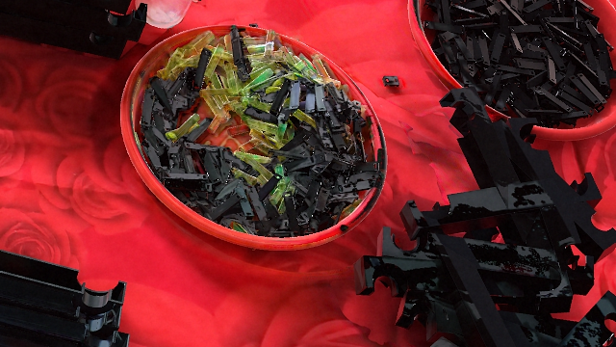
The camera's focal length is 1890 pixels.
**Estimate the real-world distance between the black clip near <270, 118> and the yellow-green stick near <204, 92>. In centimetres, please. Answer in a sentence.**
The distance from the black clip near <270, 118> to the yellow-green stick near <204, 92> is 7 cm.

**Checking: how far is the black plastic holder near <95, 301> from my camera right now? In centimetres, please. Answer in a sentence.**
The black plastic holder near <95, 301> sits 158 cm from the camera.

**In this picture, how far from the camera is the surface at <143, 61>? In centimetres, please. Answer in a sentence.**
From the lens, the surface at <143, 61> is about 174 cm away.

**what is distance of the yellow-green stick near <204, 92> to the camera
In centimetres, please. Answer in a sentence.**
The yellow-green stick near <204, 92> lies at roughly 176 cm from the camera.

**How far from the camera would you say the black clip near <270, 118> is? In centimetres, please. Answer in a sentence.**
In camera coordinates, the black clip near <270, 118> has a depth of 175 cm.

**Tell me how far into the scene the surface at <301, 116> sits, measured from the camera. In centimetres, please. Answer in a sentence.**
Measured from the camera, the surface at <301, 116> is 175 cm away.

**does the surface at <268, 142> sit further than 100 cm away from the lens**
yes

